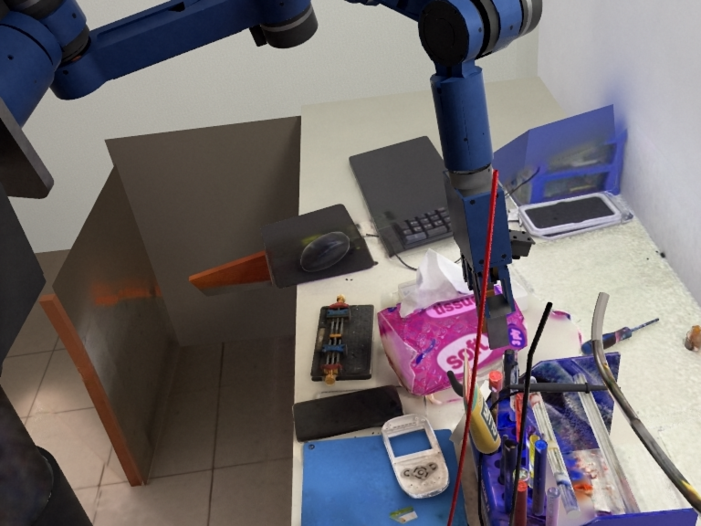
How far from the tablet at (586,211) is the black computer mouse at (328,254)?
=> 19 inches
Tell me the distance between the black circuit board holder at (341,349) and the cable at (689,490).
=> 25 inches
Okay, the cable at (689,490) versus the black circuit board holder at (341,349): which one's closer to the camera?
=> the cable
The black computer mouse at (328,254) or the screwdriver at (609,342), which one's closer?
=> the screwdriver
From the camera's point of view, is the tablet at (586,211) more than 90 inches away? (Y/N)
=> N
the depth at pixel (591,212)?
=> 51 inches
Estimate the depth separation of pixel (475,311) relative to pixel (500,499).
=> 10 inches
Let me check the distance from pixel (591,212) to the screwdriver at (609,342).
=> 14 inches
